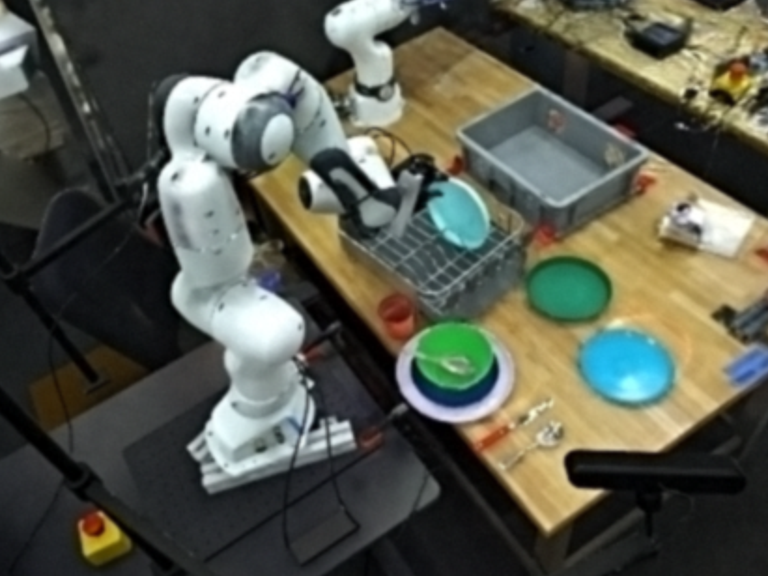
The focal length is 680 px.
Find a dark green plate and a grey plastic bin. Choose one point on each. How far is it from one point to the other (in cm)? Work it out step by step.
Dark green plate: pixel (582, 296), depth ≈ 153.2 cm
Grey plastic bin: pixel (531, 156), depth ≈ 186.7 cm
Offset in the image plane ≈ 36.7 cm
Depth offset = 186.7 - 153.2 = 33.5 cm
Straight-line distance = sqrt(offset in the image plane^2 + depth offset^2) = sqrt(36.7^2 + 33.5^2) = 49.7 cm
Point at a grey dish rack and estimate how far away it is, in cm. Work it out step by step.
Position in the image: (413, 268)
Edges: (379, 278), (534, 234)
Apparent span = sqrt((534 - 379)^2 + (278 - 234)^2) = 161 px
Actual span ≈ 36.0 cm
Distance from the camera = focal length * actual span / apparent span = 680 * 36.0 / 161 = 152.0 cm
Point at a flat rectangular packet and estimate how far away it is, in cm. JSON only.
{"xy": [725, 244], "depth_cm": 155.0}
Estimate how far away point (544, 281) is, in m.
1.579
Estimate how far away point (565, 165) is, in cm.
181.8
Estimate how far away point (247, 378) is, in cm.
115.5
